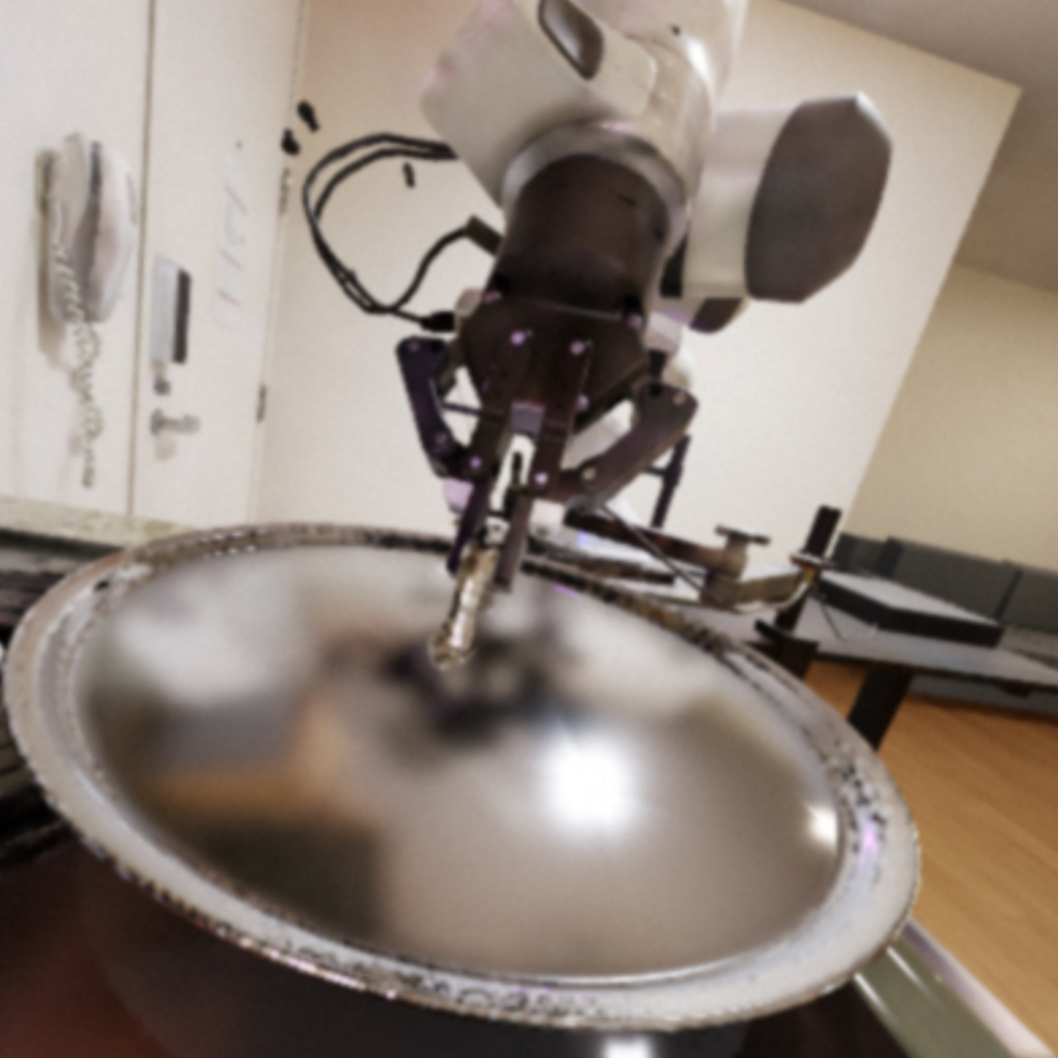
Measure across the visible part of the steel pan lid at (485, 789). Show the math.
Physical size ~ 25.8 cm
Endpoints: (51, 589), (868, 966)
Size in pixels = sqrt((868 - 51)**2 + (966 - 589)**2) = 900 px
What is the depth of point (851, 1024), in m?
0.15
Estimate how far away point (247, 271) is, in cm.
151.5
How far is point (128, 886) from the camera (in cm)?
14.8
